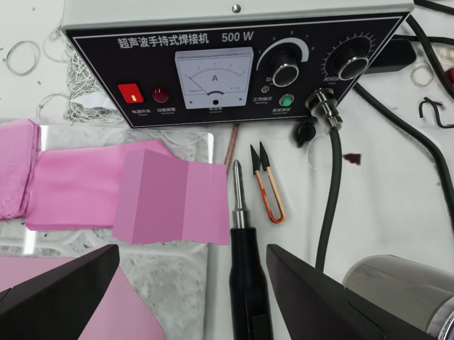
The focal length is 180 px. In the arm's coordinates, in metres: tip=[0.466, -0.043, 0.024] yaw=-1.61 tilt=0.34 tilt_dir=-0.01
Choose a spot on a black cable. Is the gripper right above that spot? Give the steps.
Black cable: at (320, 256)
Spot straight below the gripper: (206, 224)
Error right in the picture ≈ 0.113 m
Error up in the picture ≈ -0.029 m
Picture right, in the arm's axes = (cos(yaw), sin(yaw)) = (cos(-1.61), sin(-1.61)) = (-0.039, -0.999)
Picture up, in the arm's axes = (-sin(yaw), cos(yaw)) = (0.999, -0.039)
Move = error right × picture right + error up × picture up = 0.113 × (-0.039, -0.999) + (-0.029) × (0.999, -0.039) = (-0.033, -0.112) m
Goal = tip + move = (0.466, -0.043) + (-0.033, -0.112) = (0.433, -0.155) m
Length of the move = √((-0.033)² + (-0.112)²) = 0.117 m
Lined up (within 0.02 m)? 0.117 ≥ 0.02, so no
